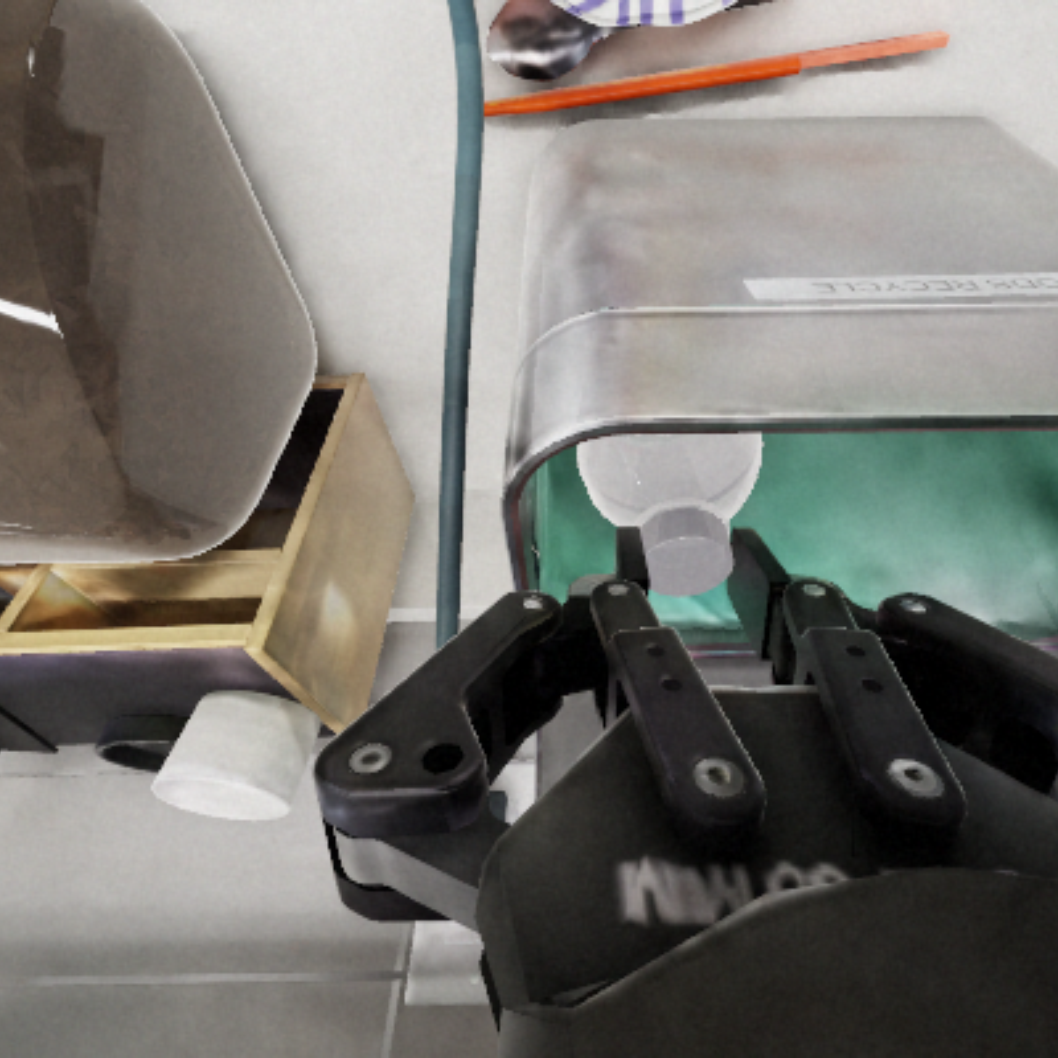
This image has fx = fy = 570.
Question: Width of the small white round container at (239, 741) please.
A: 0.057 m B: 0.031 m C: 0.016 m
Answer: A

Question: the depth at the small white round container at (239, 741)?
A: 0.267 m B: 0.187 m
Answer: A

Question: How far apart are the orange stick at (749, 72) and the small white round container at (239, 741) in real space, point to point?
A: 0.063 m B: 0.114 m C: 0.373 m D: 0.206 m
Answer: C

